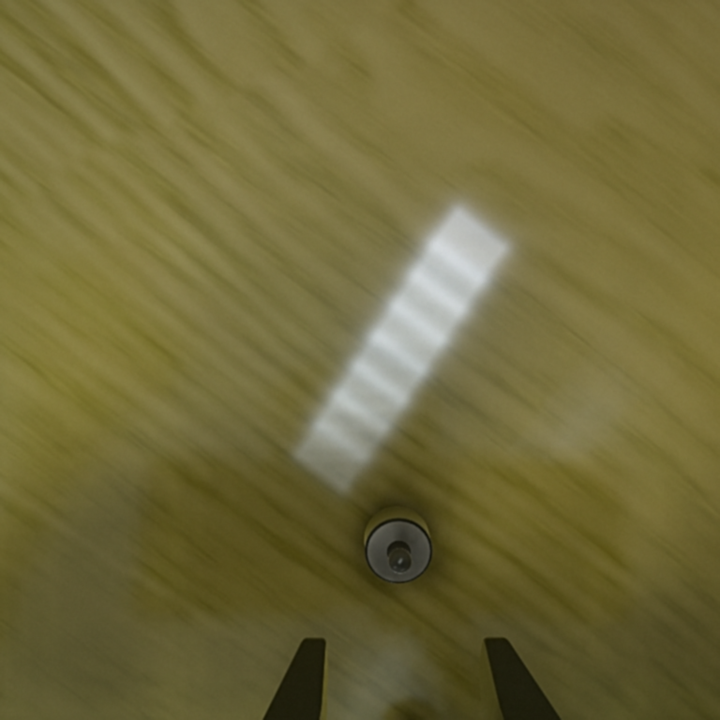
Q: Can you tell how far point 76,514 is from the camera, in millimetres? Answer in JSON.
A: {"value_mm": 154}
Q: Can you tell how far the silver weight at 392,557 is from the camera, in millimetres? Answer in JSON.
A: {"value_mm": 140}
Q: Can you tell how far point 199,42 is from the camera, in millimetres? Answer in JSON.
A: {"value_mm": 142}
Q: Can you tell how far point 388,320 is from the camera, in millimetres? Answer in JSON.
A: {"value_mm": 149}
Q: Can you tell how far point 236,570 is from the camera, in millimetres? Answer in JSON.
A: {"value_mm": 155}
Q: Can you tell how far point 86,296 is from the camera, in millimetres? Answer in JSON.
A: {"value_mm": 148}
